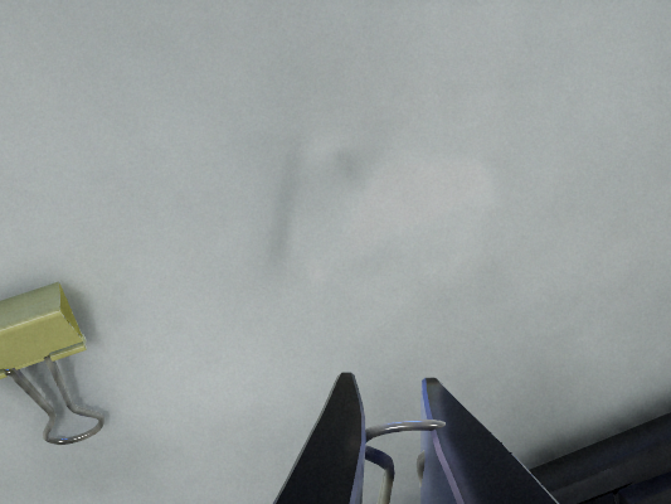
Q1. At what distance from the camera does pixel (x=507, y=206) appear? A rough figure will do.
A1. ~21 cm

Q2. Tell me the distance from the viewpoint to the binder clip at (x=411, y=423). A rough figure will do.
A2. ~12 cm

Q3. distance from camera to pixel (x=408, y=4)? A rough figure will do.
A3. ~17 cm

